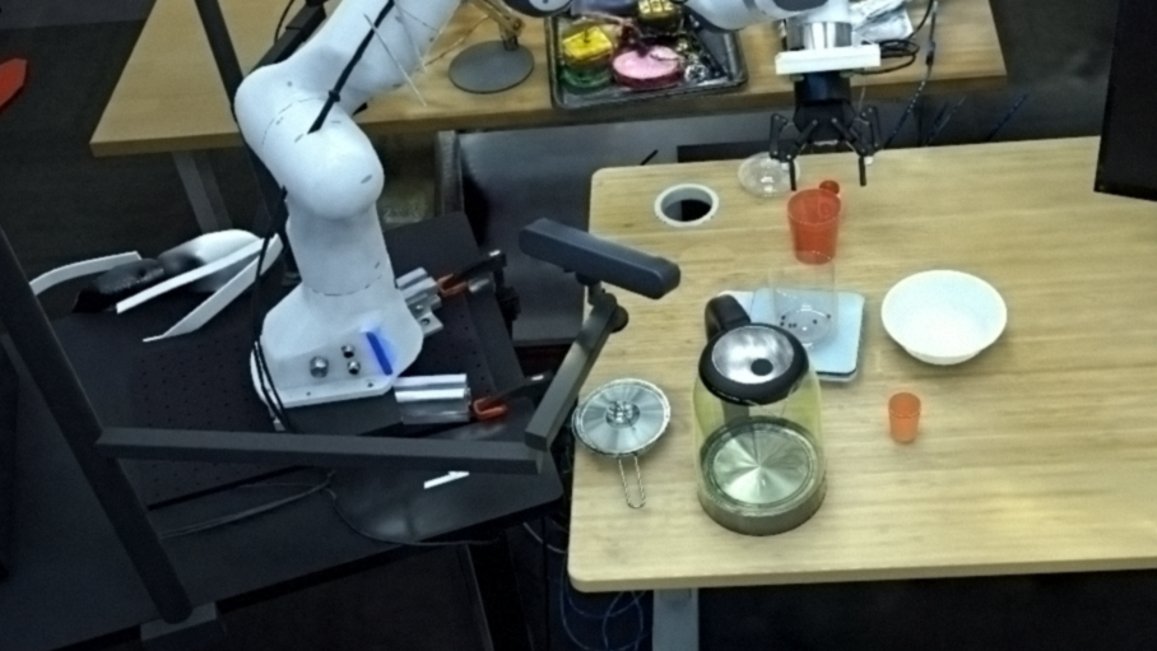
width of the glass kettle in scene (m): 0.15
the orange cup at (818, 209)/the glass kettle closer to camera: glass kettle
